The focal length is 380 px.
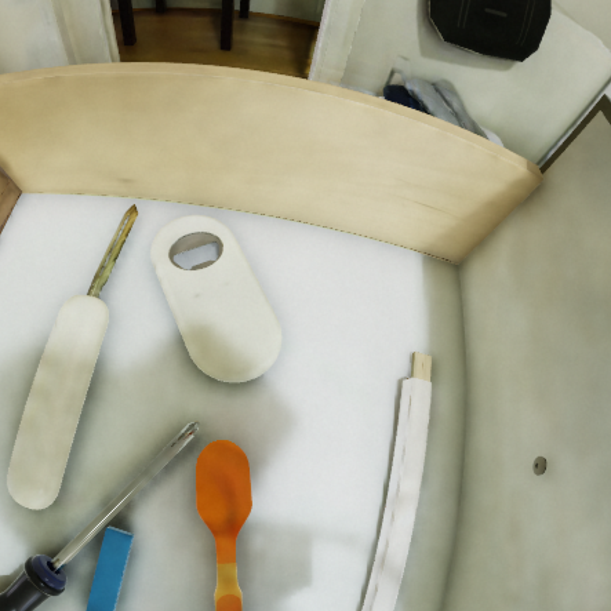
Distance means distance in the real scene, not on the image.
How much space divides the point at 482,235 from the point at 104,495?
262 mm

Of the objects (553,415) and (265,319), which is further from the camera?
(265,319)

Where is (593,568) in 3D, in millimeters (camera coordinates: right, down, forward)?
(116, 87, 90)

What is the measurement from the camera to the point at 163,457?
0.153 m

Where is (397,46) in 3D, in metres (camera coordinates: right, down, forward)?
(0.389, -0.964, 1.179)

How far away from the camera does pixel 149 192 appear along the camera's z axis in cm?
21.6

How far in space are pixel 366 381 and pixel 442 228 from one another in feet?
0.350

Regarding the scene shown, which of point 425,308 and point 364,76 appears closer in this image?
point 425,308

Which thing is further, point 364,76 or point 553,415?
point 364,76

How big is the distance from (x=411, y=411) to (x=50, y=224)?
0.246 m

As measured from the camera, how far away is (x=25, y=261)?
0.186 m

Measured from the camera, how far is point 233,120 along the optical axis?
168 mm

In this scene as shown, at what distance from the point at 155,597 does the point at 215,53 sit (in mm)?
1968

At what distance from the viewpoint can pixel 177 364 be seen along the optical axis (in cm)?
18.3

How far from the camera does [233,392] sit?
18.4cm

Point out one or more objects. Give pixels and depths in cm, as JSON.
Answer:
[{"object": "white bottle opener", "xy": [240, 327], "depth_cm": 18.8}, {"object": "chopsticks", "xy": [404, 465], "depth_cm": 18.3}, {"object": "white handled peeler", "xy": [48, 448], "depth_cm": 13.3}]

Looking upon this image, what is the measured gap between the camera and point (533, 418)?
0.512ft

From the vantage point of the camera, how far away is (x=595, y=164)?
0.449 feet
